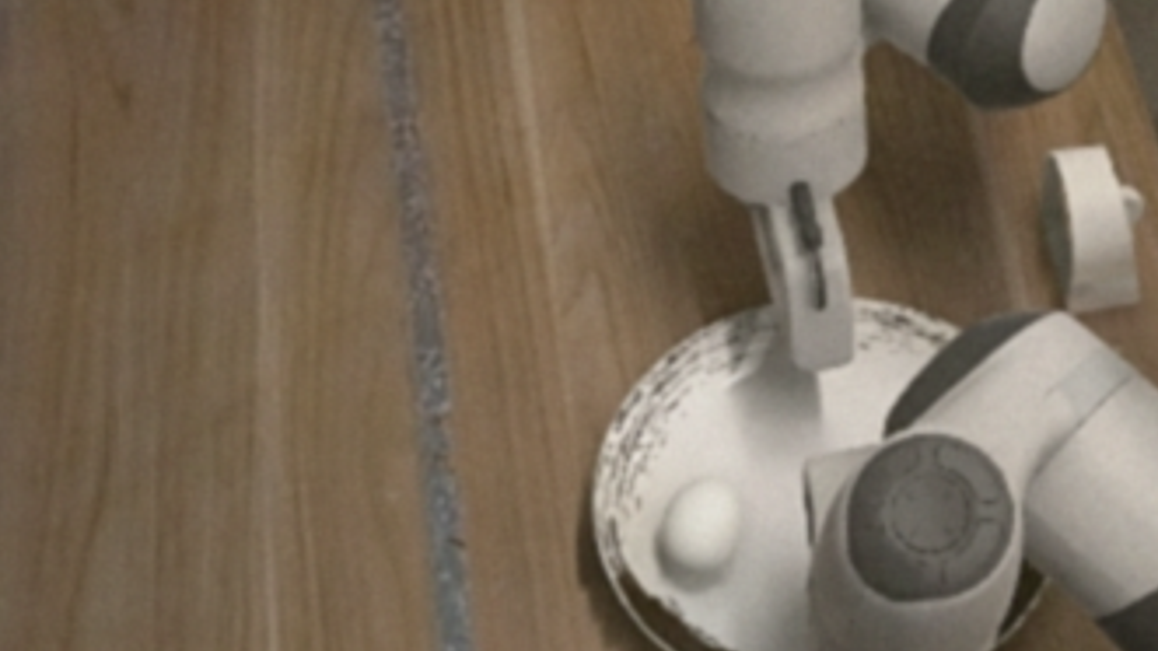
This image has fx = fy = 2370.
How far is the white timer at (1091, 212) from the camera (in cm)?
146.9
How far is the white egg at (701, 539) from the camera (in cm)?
128.2
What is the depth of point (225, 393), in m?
1.394
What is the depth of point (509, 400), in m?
1.393
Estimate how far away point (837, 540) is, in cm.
97.7
